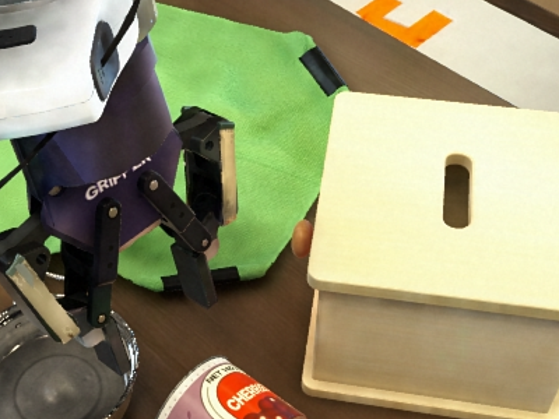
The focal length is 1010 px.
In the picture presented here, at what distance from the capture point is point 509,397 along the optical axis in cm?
57.3

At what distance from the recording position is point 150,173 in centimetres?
47.6

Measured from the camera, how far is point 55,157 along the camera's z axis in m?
0.429

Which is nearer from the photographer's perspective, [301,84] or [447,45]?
[301,84]

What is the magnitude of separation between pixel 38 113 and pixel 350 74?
0.461 meters

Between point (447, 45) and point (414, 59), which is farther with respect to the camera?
point (447, 45)

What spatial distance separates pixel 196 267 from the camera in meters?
0.530

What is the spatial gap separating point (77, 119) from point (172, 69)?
1.404 ft

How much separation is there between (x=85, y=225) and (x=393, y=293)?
0.158m

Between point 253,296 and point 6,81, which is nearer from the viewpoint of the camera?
point 6,81

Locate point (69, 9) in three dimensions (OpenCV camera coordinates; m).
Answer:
(-0.079, -0.076, 0.376)

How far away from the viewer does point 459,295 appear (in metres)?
0.507

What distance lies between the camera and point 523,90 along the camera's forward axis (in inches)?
72.07

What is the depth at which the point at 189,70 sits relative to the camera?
0.779m

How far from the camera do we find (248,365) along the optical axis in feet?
1.987

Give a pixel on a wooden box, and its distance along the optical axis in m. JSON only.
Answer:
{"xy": [491, 243], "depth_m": 0.531}

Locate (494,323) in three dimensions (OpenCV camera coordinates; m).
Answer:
(0.110, 0.059, 0.526)

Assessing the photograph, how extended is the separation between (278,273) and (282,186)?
0.075m
